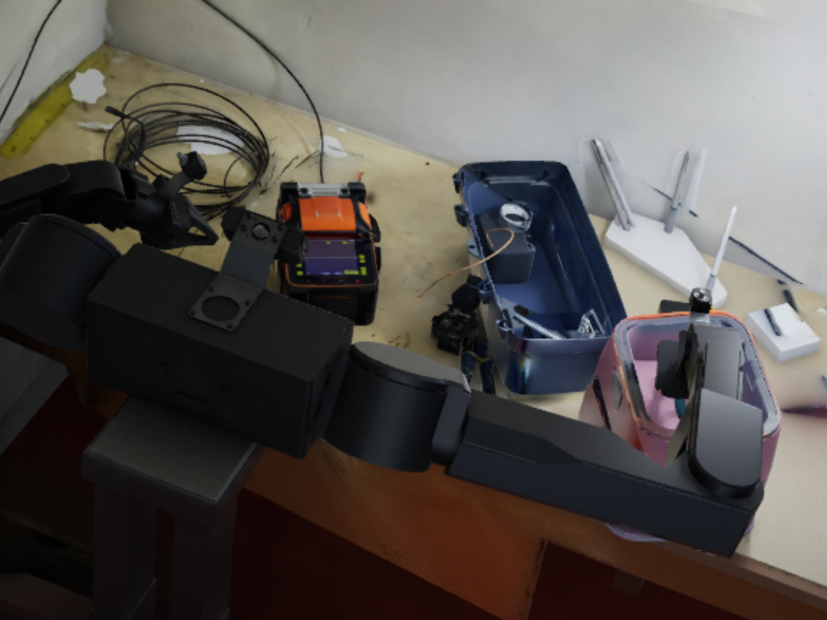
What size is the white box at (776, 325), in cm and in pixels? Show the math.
Actual size ≈ 9.5 cm
Edge pixels: (762, 310), (803, 355)
Size in the image = sqrt((803 - 762)^2 + (355 - 310)^2) = 61 px
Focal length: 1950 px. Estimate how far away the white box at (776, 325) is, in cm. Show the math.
Depth = focal length * actual size / size in the image = 1950 * 9.5 / 61 = 303.7 cm
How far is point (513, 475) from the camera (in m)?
2.06
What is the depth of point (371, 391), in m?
2.01
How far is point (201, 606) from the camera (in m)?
2.14
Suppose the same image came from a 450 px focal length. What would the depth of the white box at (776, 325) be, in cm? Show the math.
Depth = focal length * actual size / size in the image = 450 * 9.5 / 61 = 70.1 cm
